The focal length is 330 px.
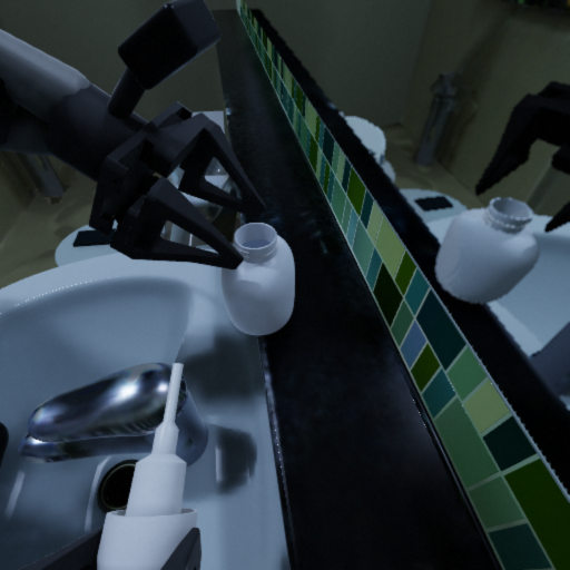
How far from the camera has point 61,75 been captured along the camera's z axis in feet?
0.648

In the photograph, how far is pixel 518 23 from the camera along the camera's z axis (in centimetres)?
13.9

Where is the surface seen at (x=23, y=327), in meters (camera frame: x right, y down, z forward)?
(-0.360, 0.059, 0.449)

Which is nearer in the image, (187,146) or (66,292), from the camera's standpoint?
(187,146)

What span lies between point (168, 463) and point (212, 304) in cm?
29.2

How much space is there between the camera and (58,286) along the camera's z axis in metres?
0.463

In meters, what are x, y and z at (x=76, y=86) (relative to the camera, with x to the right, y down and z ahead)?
(-0.130, -0.124, 0.203)

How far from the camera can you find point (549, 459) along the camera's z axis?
151 millimetres

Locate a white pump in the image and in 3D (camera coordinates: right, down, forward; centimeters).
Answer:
(161, 522), at (-5.4, 10.4, 14.3)

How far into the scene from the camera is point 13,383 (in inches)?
17.36

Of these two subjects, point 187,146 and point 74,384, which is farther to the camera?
point 74,384

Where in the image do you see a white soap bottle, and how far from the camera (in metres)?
(267,259), 0.263 metres

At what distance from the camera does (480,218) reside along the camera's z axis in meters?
0.175

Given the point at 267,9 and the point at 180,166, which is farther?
the point at 267,9

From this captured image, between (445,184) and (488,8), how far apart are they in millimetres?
83

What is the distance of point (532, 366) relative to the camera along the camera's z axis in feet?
0.505

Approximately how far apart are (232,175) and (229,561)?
314 millimetres

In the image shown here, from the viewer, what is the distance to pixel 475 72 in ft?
0.543

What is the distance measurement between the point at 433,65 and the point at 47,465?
59.6 centimetres
